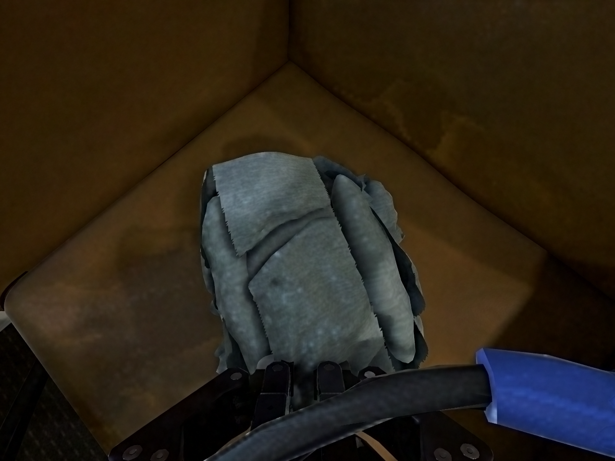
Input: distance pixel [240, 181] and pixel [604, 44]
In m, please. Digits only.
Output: 0.251
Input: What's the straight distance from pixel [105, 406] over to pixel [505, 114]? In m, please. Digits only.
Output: 0.484
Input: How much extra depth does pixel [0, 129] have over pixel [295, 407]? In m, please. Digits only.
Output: 0.087
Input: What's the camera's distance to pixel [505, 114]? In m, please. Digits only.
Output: 0.266
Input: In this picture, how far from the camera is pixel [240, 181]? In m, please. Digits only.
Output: 0.172
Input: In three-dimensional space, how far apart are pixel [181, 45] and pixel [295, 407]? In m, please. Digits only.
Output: 0.344
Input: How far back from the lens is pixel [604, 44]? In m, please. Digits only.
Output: 0.201
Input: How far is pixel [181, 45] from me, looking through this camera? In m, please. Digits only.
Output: 0.315
